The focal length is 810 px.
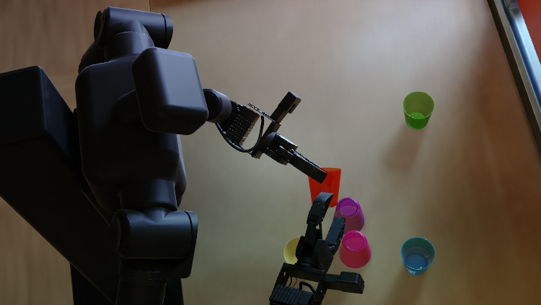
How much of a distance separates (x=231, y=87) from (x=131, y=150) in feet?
2.532

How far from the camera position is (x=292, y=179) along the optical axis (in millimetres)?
2056

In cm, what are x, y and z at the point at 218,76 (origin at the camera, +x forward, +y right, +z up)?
(221.2, -14.0, 20.7)

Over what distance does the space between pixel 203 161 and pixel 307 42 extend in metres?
0.444

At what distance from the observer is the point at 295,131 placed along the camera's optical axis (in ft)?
6.936

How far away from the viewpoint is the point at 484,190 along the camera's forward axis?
1991mm

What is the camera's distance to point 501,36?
7.355 feet

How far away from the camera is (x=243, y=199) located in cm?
204.7

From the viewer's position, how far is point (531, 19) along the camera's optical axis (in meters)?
2.037

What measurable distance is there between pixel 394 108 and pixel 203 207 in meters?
0.557

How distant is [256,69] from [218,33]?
0.536ft

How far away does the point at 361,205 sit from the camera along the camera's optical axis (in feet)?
6.584

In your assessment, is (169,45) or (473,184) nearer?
(473,184)

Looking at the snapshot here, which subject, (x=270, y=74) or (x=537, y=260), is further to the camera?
(x=270, y=74)

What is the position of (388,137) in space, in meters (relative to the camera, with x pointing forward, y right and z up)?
(2.079, 0.301, 0.038)

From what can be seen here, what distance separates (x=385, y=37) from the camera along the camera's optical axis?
221.1cm
